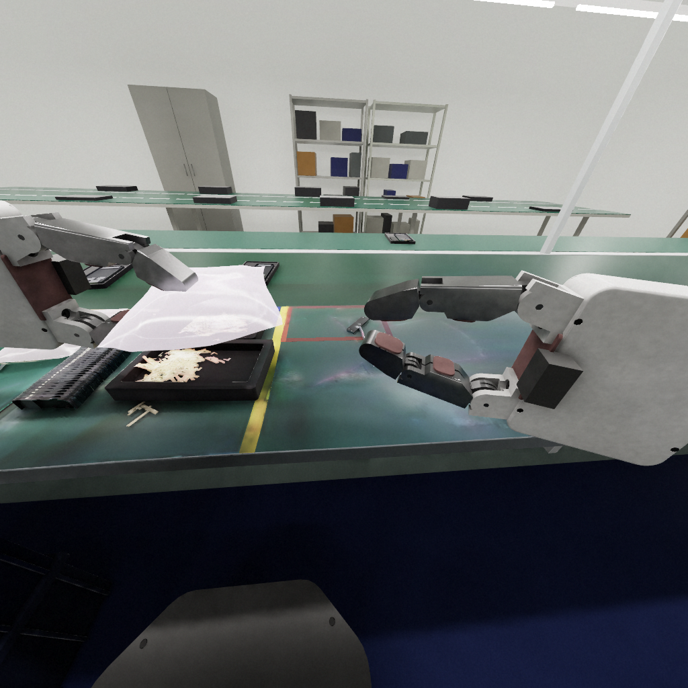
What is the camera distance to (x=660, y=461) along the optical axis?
0.700 ft

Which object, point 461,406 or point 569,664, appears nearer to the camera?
point 461,406

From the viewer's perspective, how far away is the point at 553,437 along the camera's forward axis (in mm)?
234

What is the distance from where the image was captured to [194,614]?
20.18 inches

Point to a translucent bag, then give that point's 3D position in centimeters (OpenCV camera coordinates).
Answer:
[251,309], at (-9.9, -3.7, 25.5)

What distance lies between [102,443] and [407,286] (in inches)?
16.13

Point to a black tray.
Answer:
(236,371)

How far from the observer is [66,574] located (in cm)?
60.0

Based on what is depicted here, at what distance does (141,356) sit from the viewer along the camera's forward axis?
39.4 centimetres

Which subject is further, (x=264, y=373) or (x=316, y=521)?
(x=316, y=521)

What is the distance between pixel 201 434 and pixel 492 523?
1073 mm

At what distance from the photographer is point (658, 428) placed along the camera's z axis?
0.657 feet

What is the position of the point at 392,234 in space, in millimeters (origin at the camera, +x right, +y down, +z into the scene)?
(262, -600, 1302)

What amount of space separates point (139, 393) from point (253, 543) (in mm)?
766

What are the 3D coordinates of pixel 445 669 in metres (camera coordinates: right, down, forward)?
(0.263, 0.841, 0.616)

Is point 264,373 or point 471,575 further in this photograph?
point 471,575

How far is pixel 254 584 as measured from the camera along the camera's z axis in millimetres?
552

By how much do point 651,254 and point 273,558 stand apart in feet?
6.854

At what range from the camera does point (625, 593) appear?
0.739 meters
